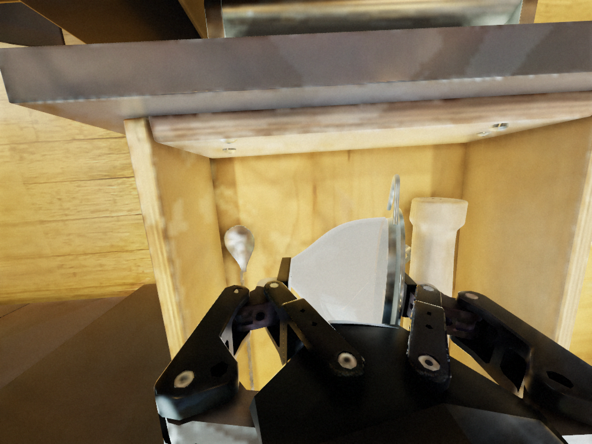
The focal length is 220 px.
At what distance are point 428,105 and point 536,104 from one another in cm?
6.0

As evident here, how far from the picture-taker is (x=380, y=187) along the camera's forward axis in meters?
0.209

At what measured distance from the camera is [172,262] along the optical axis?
0.412 feet

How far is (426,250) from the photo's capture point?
0.190 m

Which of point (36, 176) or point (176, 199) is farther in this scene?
point (36, 176)

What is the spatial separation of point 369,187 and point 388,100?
0.105 m

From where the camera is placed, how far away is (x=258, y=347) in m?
0.237

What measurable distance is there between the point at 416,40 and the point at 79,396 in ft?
1.966

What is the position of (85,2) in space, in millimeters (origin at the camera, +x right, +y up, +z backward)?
(-97, 101, -99)

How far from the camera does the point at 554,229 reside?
0.140m

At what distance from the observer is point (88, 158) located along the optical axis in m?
0.757

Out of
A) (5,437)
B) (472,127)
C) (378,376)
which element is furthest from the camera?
(5,437)

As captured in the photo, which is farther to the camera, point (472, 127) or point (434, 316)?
point (472, 127)

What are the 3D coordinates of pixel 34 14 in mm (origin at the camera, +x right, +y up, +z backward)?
(-803, 636, -662)

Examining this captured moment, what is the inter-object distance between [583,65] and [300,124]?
121mm

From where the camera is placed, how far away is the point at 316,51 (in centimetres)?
8.5

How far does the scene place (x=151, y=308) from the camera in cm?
59.5
